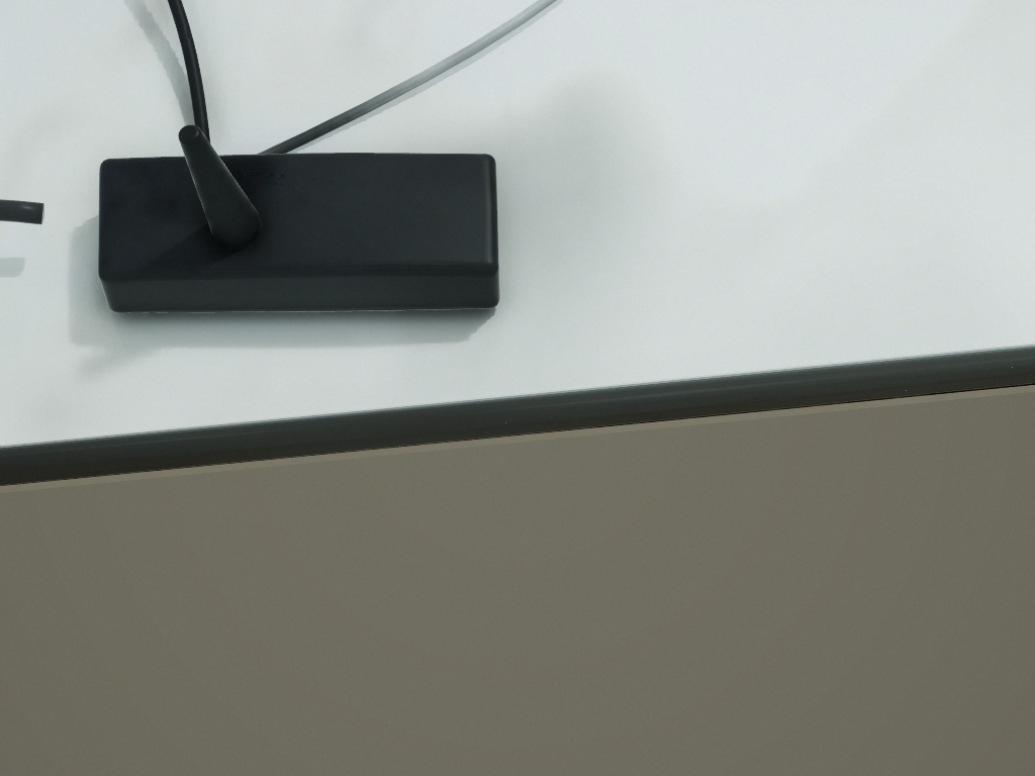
Please, the length of the black rectangular block at [416, 208]? Tell me briefly.
around 0.150 meters
How wide must the gripper open to fit around the black rectangular block at [416, 208]? Tell me briefly.
Around 0.060 meters, I'd say.
